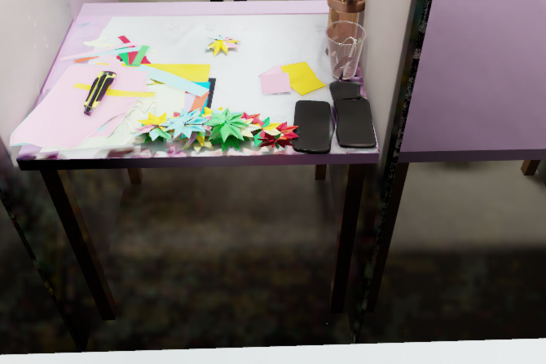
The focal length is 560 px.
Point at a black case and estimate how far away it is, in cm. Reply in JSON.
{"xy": [356, 123], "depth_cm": 127.3}
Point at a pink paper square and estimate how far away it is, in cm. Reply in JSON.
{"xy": [270, 82], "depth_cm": 138.8}
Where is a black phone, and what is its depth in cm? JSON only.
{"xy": [310, 139], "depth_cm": 123.5}
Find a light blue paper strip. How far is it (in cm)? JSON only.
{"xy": [188, 84], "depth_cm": 137.4}
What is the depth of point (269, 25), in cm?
159.1
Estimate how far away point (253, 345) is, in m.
1.682
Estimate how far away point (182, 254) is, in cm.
191.9
